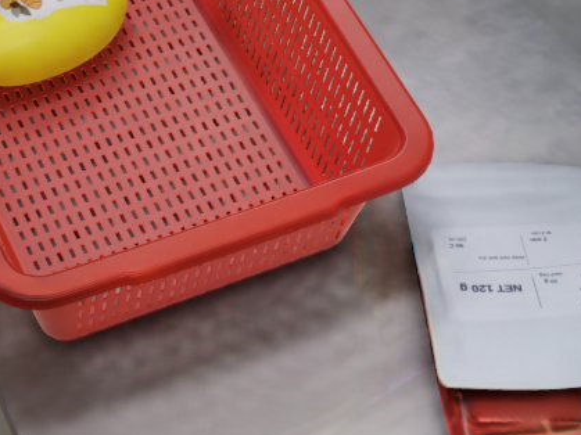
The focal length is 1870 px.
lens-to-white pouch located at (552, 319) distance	107 centimeters
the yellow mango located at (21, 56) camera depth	115 centimeters
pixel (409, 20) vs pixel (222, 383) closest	Pixel (222, 383)
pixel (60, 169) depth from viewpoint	115 centimeters
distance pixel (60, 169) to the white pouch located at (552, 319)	32 centimeters
